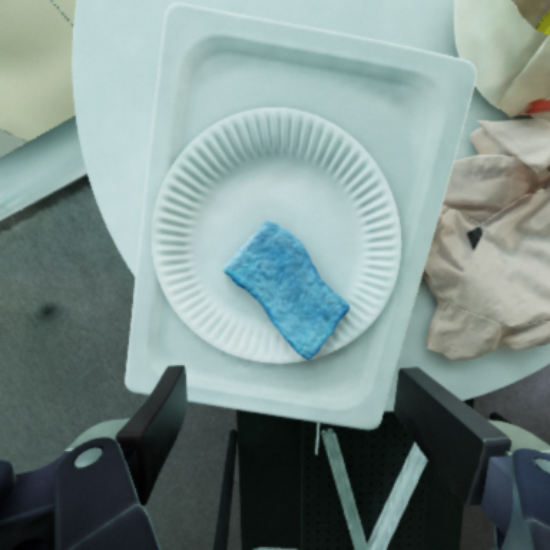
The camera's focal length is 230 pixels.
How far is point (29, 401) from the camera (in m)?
1.210
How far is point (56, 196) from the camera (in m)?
1.080
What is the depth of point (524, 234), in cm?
35.3
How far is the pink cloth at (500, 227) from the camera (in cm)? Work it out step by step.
True span ≈ 33.7 cm
Edges: (500, 122), (500, 348)
Span in the image = 348 - 122 = 226 px
Depth = focal length * true span / span in the image = 230 * 33.7 / 226 = 34.3 cm
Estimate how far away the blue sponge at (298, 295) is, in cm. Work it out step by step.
True span ≈ 11.1 cm
Edges: (248, 240), (332, 334)
Span in the image = sqrt((332 - 248)^2 + (334 - 240)^2) = 126 px
Depth = focal length * true span / span in the image = 230 * 11.1 / 126 = 20.3 cm
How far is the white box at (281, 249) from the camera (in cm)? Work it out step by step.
True span ≈ 35.0 cm
Edges: (251, 412), (323, 30)
Span in the image = sqrt((323 - 251)^2 + (412 - 30)^2) = 389 px
Depth = focal length * true span / span in the image = 230 * 35.0 / 389 = 20.7 cm
